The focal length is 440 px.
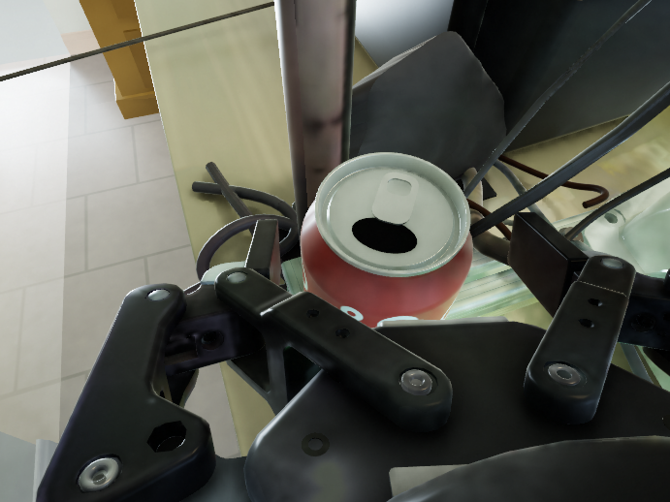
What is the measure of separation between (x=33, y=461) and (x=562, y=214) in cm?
104.5

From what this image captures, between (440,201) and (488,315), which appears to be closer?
(440,201)

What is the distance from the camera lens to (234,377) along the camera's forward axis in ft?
0.910

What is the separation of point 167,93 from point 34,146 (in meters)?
1.410

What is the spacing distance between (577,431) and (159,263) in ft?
4.285

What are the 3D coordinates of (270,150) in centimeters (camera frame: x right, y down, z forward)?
(-5.7, -9.0, 38.7)

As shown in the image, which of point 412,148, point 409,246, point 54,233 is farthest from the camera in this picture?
point 54,233

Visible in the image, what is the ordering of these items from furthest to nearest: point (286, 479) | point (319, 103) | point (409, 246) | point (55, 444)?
point (55, 444), point (319, 103), point (409, 246), point (286, 479)

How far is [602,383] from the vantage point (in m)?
0.076

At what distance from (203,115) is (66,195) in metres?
1.226

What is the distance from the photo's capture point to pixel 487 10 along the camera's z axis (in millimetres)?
329

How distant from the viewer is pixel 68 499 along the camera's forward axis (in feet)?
0.207

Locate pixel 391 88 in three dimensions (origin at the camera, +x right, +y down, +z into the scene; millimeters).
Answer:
(36, -104, 274)

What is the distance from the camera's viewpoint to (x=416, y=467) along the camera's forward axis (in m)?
0.067

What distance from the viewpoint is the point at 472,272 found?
28.7 cm

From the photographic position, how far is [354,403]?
0.262 ft

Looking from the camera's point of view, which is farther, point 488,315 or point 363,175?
point 488,315

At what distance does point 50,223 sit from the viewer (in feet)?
4.387

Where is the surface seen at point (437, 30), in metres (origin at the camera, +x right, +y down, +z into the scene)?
(0.078, -0.167, 0.324)

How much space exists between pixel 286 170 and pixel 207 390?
2.768 ft

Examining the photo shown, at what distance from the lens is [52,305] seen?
3.897 feet

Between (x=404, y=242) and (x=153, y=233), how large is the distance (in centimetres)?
130.5
